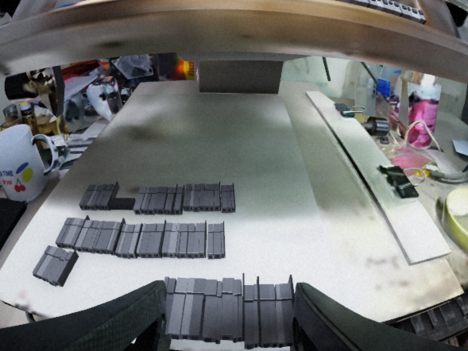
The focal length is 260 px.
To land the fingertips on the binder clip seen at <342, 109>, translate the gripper 0.128 m to the right, 0.068 m up and 0.240 m forward.
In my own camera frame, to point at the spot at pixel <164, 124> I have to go up.
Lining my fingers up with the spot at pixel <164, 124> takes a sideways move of 0.079 m to the left.
